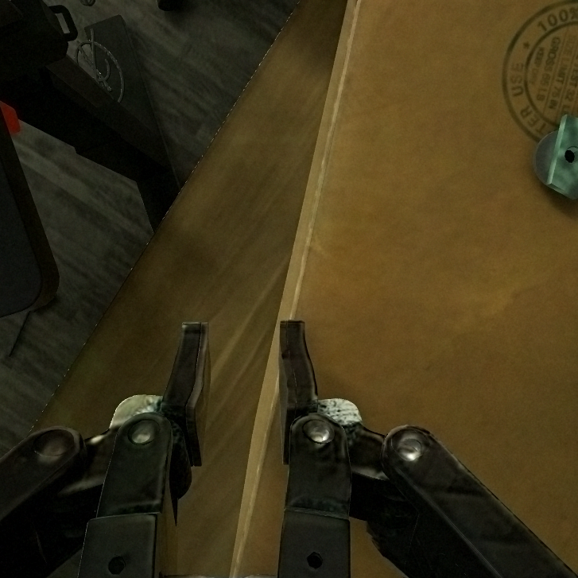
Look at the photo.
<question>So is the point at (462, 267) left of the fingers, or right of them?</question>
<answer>right</answer>
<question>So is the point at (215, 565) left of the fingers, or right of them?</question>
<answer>left</answer>
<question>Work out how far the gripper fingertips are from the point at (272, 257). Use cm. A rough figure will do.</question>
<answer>about 28 cm</answer>
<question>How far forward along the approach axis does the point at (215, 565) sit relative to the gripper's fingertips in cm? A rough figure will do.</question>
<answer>about 12 cm</answer>
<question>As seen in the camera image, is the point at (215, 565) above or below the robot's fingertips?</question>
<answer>below</answer>
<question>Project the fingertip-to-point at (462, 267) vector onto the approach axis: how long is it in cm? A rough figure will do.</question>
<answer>about 3 cm</answer>
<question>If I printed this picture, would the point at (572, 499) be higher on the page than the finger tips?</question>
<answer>no</answer>
